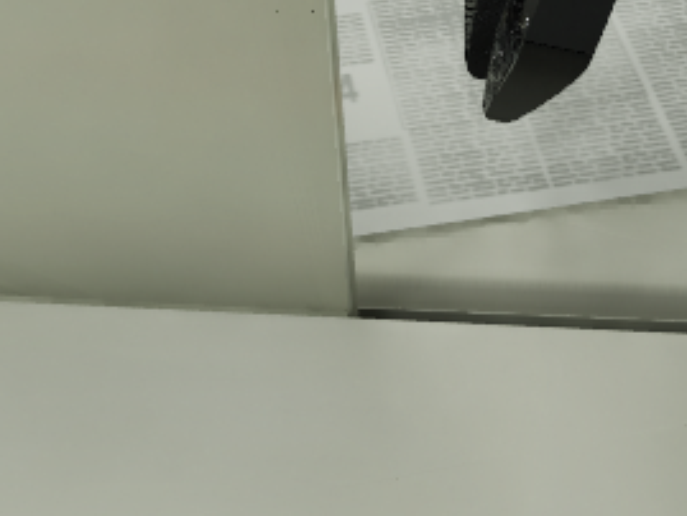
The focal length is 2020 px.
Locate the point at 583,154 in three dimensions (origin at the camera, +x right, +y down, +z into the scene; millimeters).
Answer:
(93, -40, 780)

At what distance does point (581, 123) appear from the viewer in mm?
797

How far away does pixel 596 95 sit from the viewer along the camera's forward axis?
2.664 feet

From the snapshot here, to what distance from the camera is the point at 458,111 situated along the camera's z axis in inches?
31.92

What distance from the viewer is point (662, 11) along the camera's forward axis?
2.819ft

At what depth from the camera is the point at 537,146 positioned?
787mm

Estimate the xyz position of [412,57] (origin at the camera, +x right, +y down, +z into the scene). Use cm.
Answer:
(2.9, -8.4, 84.5)

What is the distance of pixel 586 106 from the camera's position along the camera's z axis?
80.7 centimetres

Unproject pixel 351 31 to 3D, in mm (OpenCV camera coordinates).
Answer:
(3, -97, 865)

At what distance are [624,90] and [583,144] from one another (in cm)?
4.1

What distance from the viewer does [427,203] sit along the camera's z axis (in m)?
0.763

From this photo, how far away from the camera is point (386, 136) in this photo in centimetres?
80.0

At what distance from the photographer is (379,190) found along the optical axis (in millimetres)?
772
